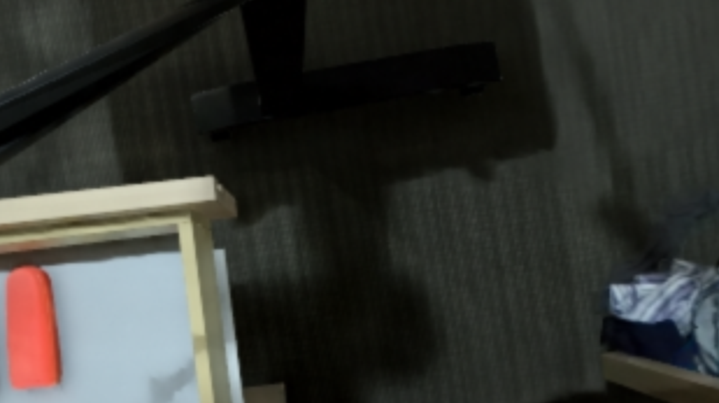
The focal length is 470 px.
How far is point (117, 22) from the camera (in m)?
1.002
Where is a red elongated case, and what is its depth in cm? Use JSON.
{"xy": [40, 366], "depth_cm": 44.9}
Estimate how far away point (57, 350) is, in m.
0.458
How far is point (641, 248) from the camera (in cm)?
106.7
